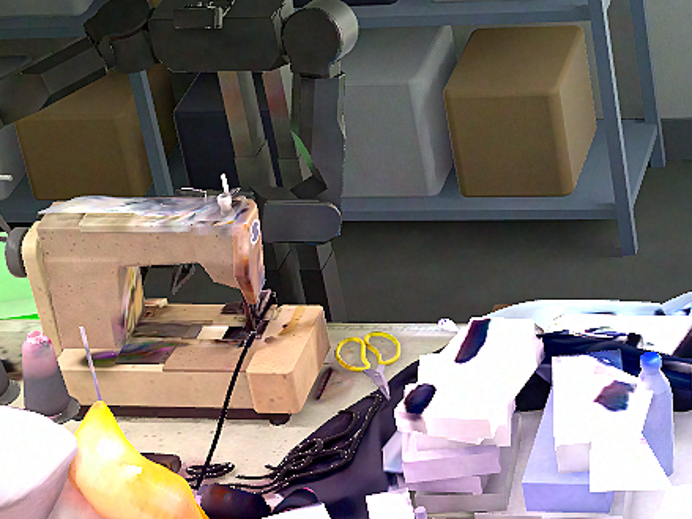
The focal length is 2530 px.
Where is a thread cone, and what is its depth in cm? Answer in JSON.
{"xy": [52, 390], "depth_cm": 433.4}
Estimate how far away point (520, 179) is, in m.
6.221
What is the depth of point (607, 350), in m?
4.189
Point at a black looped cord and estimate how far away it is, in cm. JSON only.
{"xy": [287, 466], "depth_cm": 434.1}
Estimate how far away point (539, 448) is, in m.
4.079
